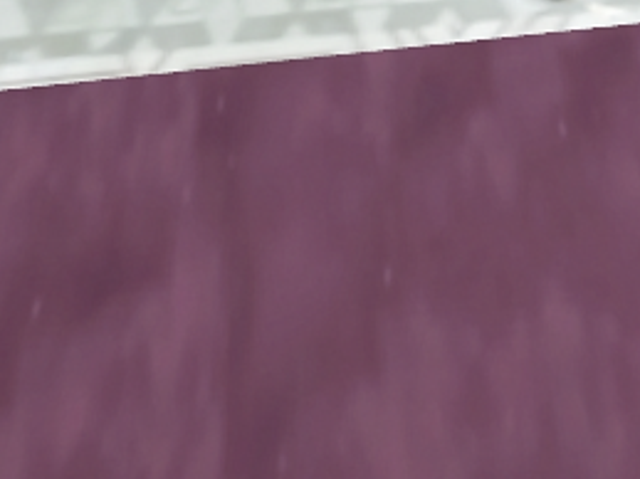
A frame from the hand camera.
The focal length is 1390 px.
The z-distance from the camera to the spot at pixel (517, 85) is 319 mm.
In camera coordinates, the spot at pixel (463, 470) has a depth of 257 mm.
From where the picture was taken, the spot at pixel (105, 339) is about 291 mm away.
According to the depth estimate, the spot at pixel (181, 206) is 312 mm from the camera.
